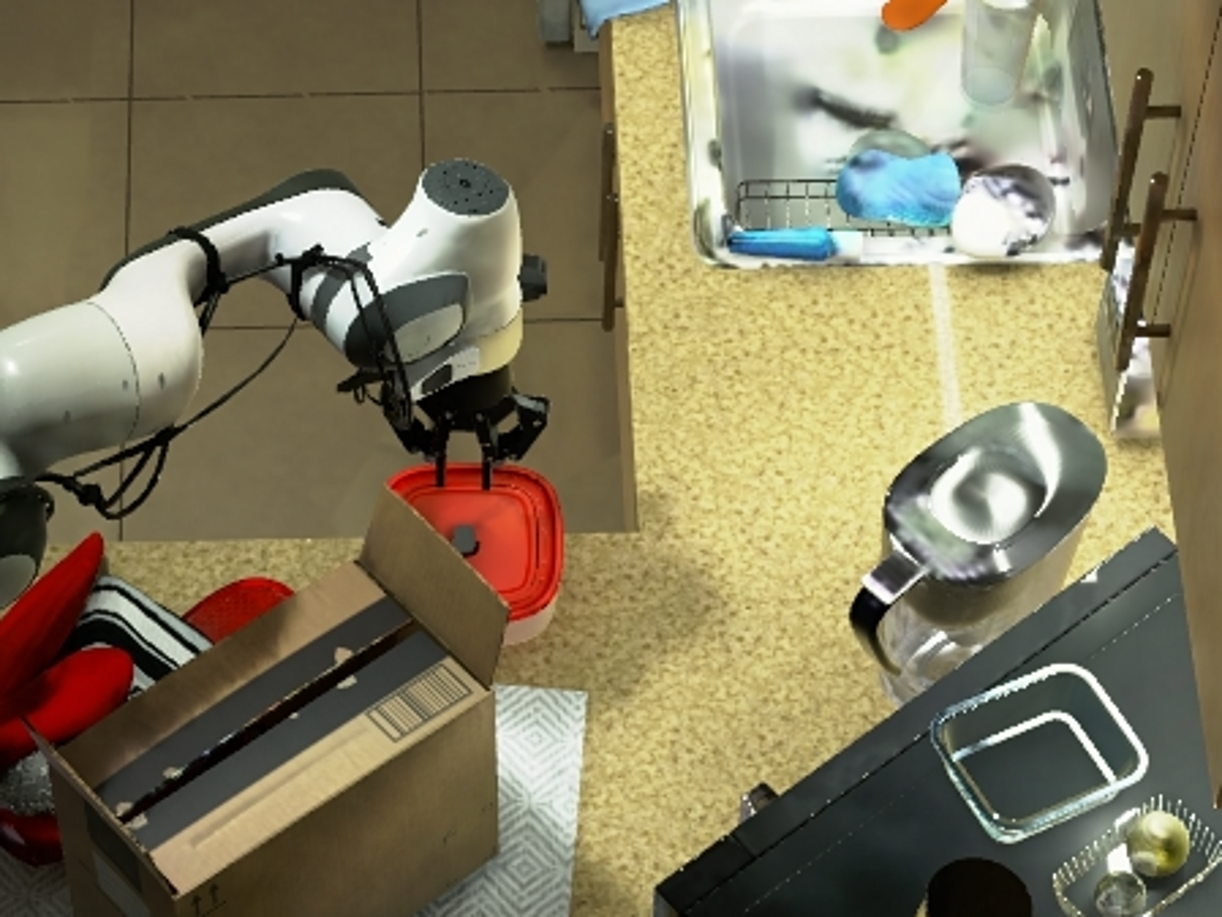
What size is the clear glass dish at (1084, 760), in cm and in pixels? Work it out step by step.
Real span ≈ 13.3 cm
Opposite edges: (958, 789), (1116, 710)
Span in the image = √((1116 - 958)² + (789 - 710)²) = 177 px
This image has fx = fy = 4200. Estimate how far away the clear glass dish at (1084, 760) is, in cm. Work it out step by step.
Distance from the camera = focal length · real span / span in the image = 4200 · 13.3 / 177 = 315.6 cm
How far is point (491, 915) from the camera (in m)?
3.447
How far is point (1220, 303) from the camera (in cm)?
275.7
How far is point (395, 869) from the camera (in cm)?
336.6
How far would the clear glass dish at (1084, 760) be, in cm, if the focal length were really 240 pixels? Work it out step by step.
Distance from the camera = focal length · real span / span in the image = 240 · 13.3 / 177 = 18.0 cm
